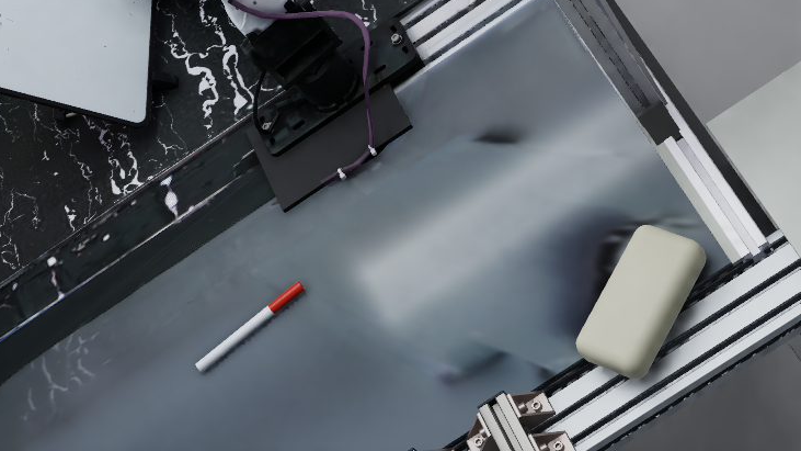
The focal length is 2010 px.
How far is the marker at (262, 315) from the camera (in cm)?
214.5
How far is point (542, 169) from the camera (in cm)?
205.5
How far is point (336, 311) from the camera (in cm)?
209.4
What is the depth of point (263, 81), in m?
2.31
